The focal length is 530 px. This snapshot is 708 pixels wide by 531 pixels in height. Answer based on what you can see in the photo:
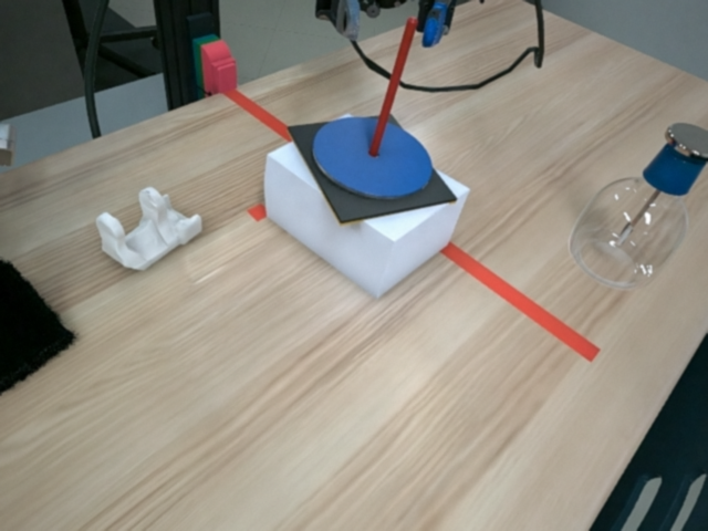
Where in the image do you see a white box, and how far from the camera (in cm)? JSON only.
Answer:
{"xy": [372, 263], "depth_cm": 46.7}

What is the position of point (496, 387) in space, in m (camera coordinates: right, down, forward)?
(0.119, 0.102, 0.445)

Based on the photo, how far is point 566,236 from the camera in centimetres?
58.5

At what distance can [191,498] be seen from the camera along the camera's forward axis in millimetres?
358

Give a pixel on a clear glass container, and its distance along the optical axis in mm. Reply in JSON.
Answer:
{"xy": [624, 222], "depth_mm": 483}

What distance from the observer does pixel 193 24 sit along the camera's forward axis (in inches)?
25.97

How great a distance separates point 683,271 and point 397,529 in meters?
0.42

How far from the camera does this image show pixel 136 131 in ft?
2.02

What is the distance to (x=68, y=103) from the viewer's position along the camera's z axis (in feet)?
3.31

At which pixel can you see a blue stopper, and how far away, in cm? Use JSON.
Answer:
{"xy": [678, 178], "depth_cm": 45.5}

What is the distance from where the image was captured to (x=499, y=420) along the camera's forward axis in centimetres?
42.5

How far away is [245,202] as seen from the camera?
0.56 m

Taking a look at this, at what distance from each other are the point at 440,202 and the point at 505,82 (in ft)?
1.41

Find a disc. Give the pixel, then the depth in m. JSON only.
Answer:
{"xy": [345, 159], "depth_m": 0.472}

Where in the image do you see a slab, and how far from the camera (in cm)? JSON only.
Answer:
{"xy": [349, 214], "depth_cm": 44.0}

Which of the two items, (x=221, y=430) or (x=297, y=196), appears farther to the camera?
(x=297, y=196)

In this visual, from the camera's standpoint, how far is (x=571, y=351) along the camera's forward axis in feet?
1.57

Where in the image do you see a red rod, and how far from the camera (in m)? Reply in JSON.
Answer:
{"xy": [378, 137], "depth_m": 0.469}

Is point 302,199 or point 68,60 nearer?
point 302,199

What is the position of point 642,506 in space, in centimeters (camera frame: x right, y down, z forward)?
(62.6, 52.3, 115.6)

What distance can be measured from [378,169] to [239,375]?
21.3cm

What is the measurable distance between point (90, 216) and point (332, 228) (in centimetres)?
24.1
